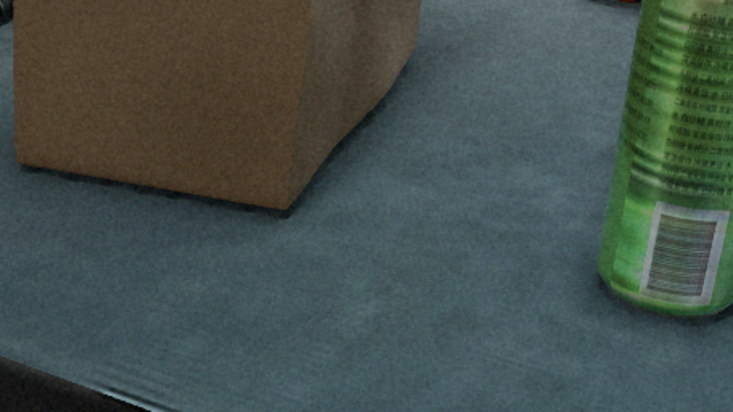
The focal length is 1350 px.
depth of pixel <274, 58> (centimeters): 53
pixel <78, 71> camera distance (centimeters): 56
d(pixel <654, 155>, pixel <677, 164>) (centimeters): 1
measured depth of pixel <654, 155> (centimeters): 49
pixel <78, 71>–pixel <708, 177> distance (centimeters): 26
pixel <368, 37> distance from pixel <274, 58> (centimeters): 11
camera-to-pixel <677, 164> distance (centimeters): 49
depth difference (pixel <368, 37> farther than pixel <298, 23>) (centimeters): 11
